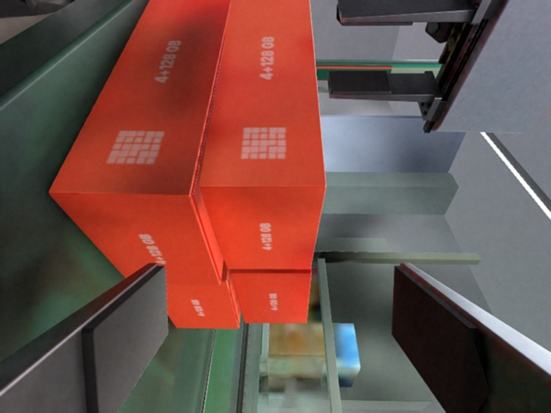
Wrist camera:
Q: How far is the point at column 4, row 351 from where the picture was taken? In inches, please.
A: 4.2 in
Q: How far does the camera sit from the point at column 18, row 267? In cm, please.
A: 11.3 cm
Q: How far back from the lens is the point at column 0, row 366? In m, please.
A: 0.062 m
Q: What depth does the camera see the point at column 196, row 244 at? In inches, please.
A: 6.1 in
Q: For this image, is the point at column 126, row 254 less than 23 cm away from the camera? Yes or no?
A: yes
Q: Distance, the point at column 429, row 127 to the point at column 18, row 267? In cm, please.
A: 33.0 cm
